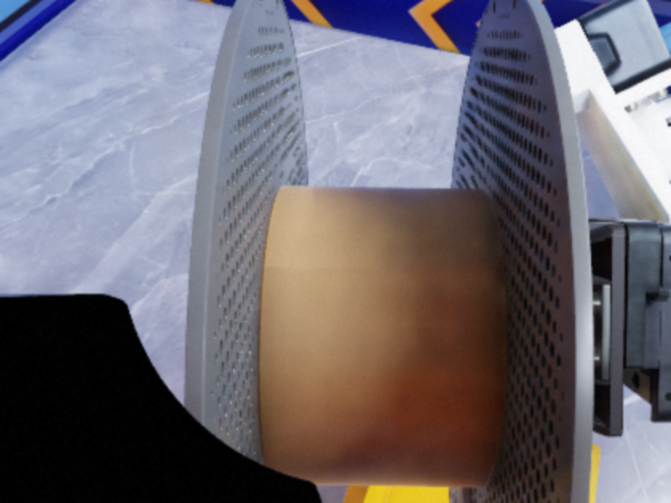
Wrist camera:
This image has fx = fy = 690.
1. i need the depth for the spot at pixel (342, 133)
The distance between the camera and the spot at pixel (342, 133) comes out to 67.2 cm.
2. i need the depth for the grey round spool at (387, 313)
The distance between the camera and the grey round spool at (387, 313) comes out to 16.8 cm.
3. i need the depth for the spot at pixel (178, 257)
The distance between the camera and the spot at pixel (178, 257) comes out to 56.7 cm.
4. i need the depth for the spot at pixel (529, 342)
The distance between the camera and the spot at pixel (529, 342) comes out to 14.3 cm.
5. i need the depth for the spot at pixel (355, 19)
The distance between the camera and the spot at pixel (355, 19) comes out to 86.4 cm.
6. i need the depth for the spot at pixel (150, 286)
The distance between the camera and the spot at pixel (150, 286) comes out to 54.7 cm.
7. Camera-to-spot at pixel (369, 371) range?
The spot at pixel (369, 371) is at a depth of 16.7 cm.
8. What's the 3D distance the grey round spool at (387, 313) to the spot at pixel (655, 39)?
The distance separating the grey round spool at (387, 313) and the spot at pixel (655, 39) is roughly 15.5 cm.
